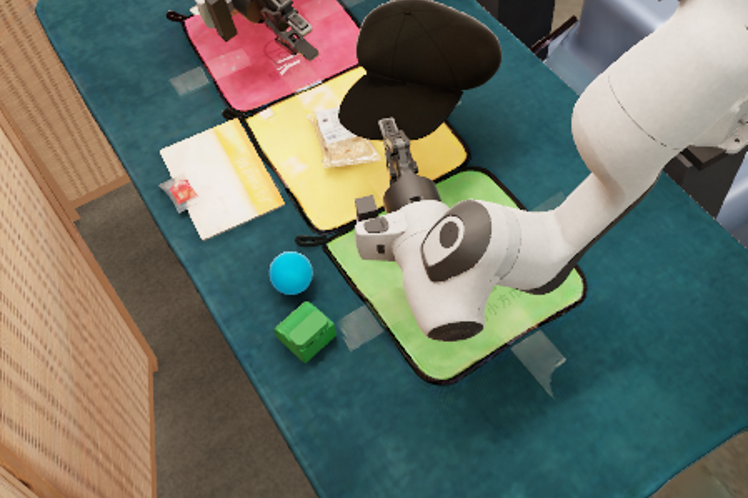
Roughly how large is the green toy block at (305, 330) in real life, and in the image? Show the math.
Real size ≈ 6.7 cm
Opposite edges: (289, 314), (323, 348)
Size in the image = √((323 − 289)² + (348 − 314)²) = 48 px
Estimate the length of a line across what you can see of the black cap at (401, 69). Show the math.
Real size ≈ 17.2 cm
Opposite edges: (356, 58), (471, 88)
Size in the image = √((471 − 356)² + (88 − 58)²) = 119 px
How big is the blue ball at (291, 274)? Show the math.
Real size ≈ 6.2 cm
Opposite edges: (291, 251), (291, 294)
Size in the image = 294 − 251 = 43 px
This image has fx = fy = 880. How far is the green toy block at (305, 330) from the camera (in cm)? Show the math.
Depth = focal length × real size / size in the image = 880 × 6.7 / 48 = 122.8 cm
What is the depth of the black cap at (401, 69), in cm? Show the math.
Depth = focal length × real size / size in the image = 880 × 17.2 / 119 = 127.2 cm
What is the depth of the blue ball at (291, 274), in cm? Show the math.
Depth = focal length × real size / size in the image = 880 × 6.2 / 43 = 126.9 cm
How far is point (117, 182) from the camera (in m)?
2.34
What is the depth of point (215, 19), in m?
1.42
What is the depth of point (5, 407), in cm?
121.8
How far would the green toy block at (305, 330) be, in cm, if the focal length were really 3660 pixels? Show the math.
Depth = focal length × real size / size in the image = 3660 × 6.7 / 48 = 510.9 cm
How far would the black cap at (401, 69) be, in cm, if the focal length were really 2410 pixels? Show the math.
Depth = focal length × real size / size in the image = 2410 × 17.2 / 119 = 348.3 cm
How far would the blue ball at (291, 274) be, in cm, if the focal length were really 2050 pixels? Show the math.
Depth = focal length × real size / size in the image = 2050 × 6.2 / 43 = 295.6 cm
